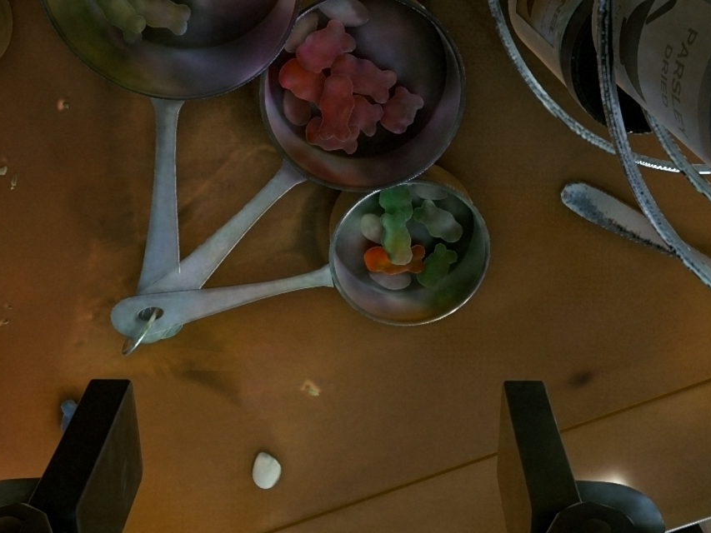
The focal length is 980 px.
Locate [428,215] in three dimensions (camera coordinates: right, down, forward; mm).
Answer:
(30, -21, 396)

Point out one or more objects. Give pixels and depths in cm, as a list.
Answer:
- red jelly sweet (334, 107): 36.5 cm
- silver wire rack (703, 271): 23.0 cm
- fork (630, 225): 40.7 cm

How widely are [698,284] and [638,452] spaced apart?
0.301 ft

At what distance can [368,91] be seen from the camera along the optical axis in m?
0.371

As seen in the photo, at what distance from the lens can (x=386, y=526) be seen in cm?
47.8

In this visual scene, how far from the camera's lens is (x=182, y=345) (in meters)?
0.425

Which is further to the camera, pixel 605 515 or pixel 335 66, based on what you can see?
pixel 335 66

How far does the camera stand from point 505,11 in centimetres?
37.1

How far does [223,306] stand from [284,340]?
0.172 feet

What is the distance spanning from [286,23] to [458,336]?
6.59 inches

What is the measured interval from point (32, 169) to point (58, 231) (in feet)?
0.090

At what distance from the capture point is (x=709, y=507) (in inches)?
19.18

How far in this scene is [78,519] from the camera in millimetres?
141

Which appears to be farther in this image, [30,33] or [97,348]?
[97,348]

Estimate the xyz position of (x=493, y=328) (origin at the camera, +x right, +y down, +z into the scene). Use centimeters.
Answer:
(6.1, 2.7, 43.2)

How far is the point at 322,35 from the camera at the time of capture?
361mm

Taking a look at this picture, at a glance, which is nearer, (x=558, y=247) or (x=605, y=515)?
(x=605, y=515)

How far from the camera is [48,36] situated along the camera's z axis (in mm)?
364
